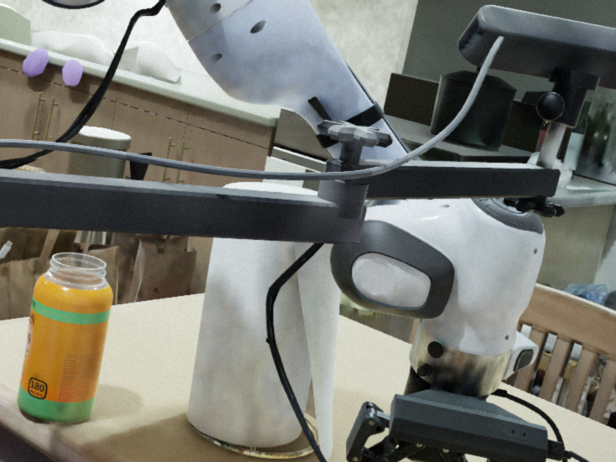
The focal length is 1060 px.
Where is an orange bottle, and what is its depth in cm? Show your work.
Position in the image: (79, 355)
Edge pixels: (52, 421), (80, 254)
Span in the image = √((80 - 52)² + (421 - 254)²) = 169 px
Real span ≈ 19.1 cm
Depth = focal length · real span / span in the image = 1060 · 19.1 / 169 = 119.8 cm
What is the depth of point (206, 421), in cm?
121.0
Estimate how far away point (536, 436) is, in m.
0.92
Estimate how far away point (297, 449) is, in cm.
123.1
